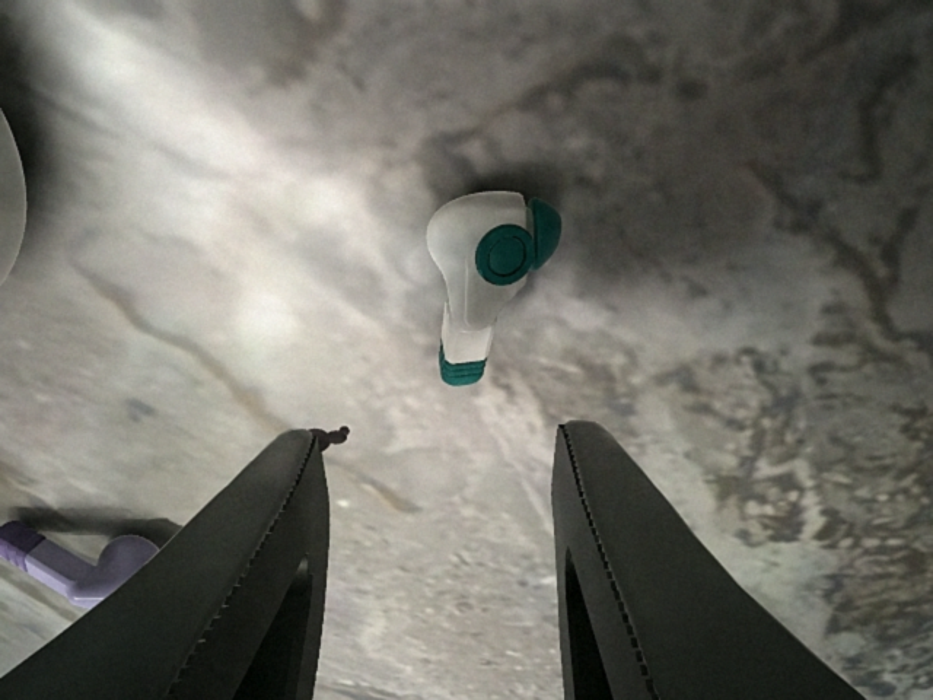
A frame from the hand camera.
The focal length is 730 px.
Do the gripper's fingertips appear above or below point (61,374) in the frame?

below

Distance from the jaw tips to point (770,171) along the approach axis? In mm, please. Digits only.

23

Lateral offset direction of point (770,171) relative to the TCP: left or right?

right

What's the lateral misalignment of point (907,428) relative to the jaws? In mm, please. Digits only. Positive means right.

74

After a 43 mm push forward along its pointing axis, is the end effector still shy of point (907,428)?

no

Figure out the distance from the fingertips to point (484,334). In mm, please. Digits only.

17

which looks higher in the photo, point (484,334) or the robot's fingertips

point (484,334)

